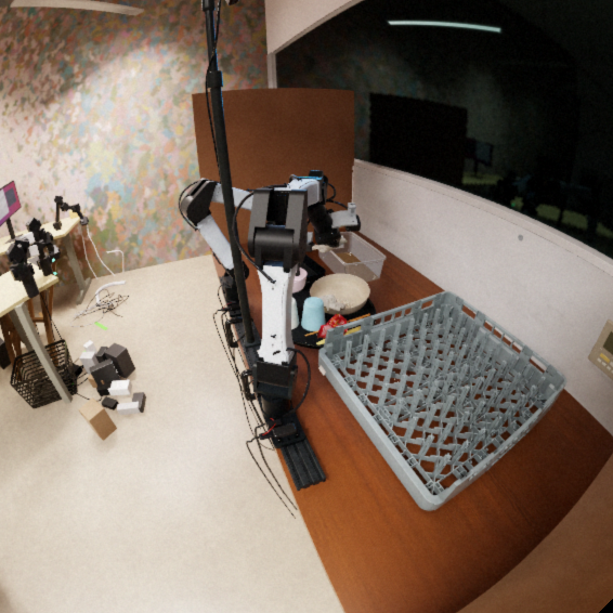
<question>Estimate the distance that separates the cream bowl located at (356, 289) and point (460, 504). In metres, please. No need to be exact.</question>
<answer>A straight line from the cream bowl located at (356, 289) to point (460, 504) would be 0.78 m long.</answer>
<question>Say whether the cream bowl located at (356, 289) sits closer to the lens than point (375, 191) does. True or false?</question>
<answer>True</answer>
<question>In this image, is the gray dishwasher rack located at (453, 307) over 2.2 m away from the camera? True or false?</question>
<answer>False</answer>
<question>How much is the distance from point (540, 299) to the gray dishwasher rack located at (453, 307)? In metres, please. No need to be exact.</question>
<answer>From point (540, 299) to the gray dishwasher rack located at (453, 307) it is 0.30 m.</answer>
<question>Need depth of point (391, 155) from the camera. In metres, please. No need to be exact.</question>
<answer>The scene depth at point (391, 155) is 1.31 m.</answer>
